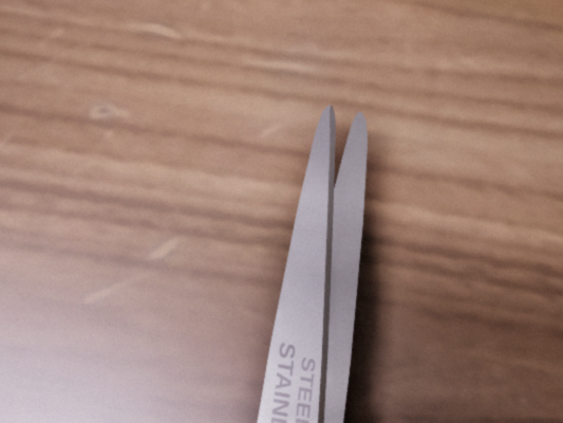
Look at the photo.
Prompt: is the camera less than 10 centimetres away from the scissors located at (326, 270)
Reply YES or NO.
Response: NO

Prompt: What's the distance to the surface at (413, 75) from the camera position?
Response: 19.0 centimetres

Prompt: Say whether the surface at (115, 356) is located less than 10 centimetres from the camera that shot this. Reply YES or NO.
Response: NO

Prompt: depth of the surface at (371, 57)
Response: 19.0 centimetres

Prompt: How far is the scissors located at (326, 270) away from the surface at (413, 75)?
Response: 5.7 centimetres

